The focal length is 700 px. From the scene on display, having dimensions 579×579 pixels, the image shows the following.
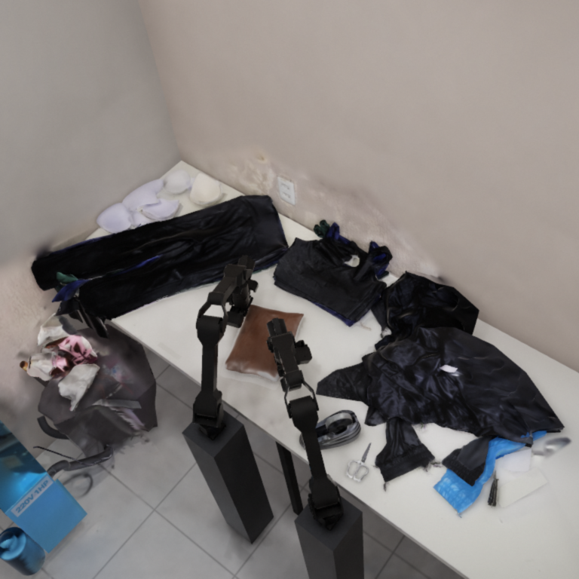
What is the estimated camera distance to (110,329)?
284.3 cm

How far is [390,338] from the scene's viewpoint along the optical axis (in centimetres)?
230.0

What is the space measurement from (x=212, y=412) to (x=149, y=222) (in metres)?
0.955

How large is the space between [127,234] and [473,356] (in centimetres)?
136.9

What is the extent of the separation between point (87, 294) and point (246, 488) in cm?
90.9

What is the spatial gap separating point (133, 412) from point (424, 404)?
130.5 cm

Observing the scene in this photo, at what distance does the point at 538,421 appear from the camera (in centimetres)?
207.0

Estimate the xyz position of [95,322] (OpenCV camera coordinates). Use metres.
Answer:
(-0.724, 0.122, 2.595)

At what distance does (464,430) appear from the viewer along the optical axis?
211.3 cm

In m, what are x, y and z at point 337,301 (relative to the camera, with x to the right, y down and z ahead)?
(0.165, 0.040, 2.393)

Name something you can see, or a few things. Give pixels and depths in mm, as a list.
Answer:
- blue box machine (40, 510): 2590 mm
- tape roll (335, 424): 2089 mm

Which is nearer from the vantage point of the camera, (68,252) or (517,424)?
(517,424)

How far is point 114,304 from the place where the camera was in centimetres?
250.0

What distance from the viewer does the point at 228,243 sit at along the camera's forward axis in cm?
259.9

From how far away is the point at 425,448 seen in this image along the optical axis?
2077 mm

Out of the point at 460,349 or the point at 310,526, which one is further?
the point at 460,349

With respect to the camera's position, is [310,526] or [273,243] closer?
[310,526]

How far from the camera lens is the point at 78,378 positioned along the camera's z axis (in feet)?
8.603
